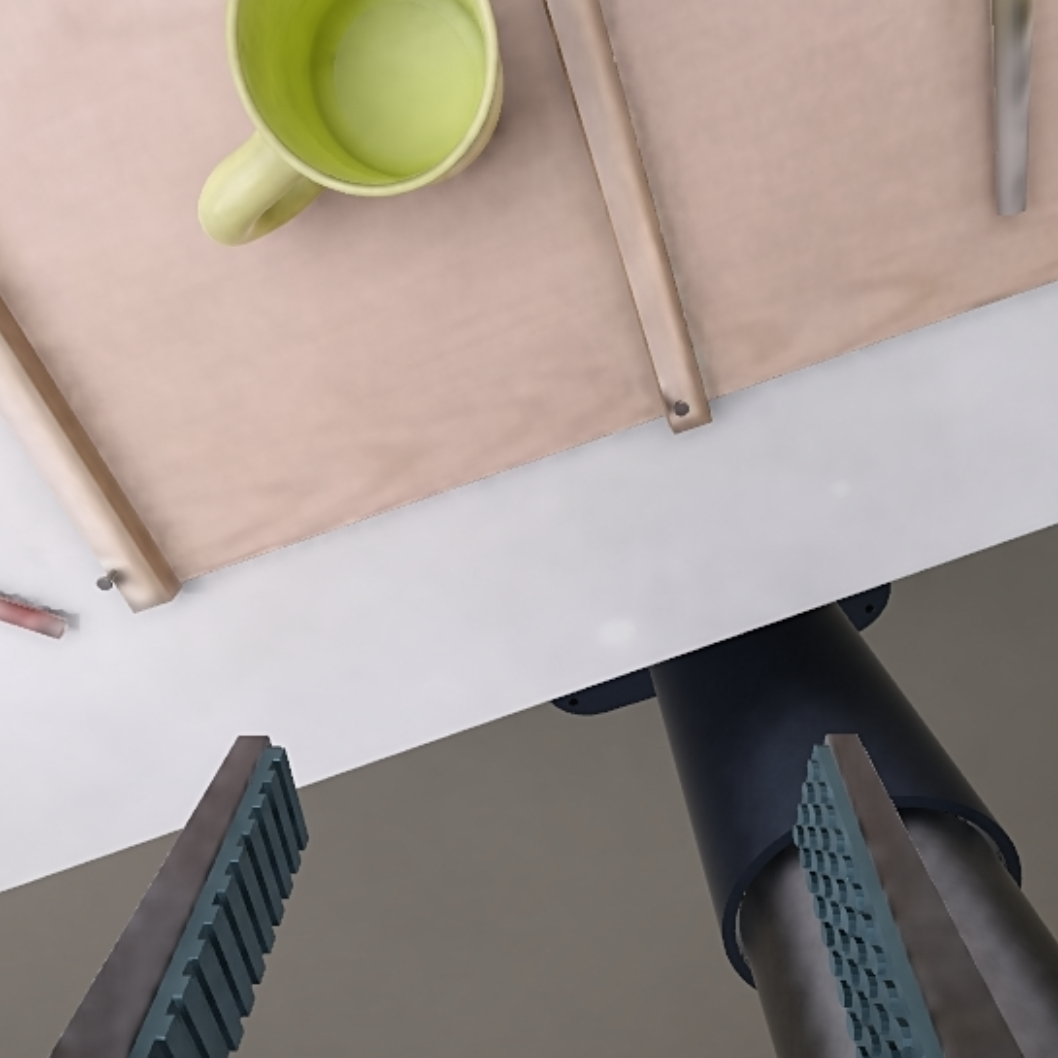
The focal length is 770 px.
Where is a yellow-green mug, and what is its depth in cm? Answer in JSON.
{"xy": [420, 80], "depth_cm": 30.8}
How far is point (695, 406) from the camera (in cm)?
36.1
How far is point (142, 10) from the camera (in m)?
0.296
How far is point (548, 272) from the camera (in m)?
0.346
